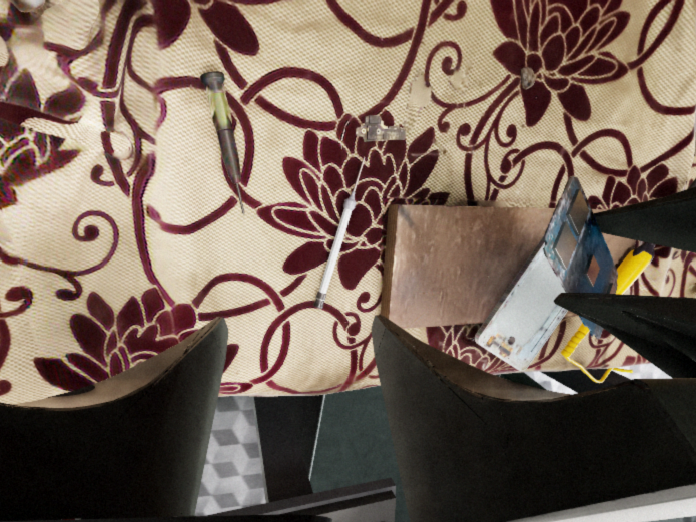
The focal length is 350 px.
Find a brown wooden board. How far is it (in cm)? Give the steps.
Position in the image: (442, 266)
Edge pixels: (466, 323), (468, 206)
Apparent size = sqrt((468 - 466)^2 + (323 - 206)^2) = 117 px
Actual size ≈ 11.8 cm
Depth = focal length * actual size / apparent size = 350 * 11.8 / 117 = 35.3 cm
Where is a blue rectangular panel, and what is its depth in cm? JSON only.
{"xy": [581, 232], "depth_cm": 21.7}
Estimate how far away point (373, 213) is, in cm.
32.3
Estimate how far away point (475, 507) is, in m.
0.07
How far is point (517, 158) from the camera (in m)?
0.35
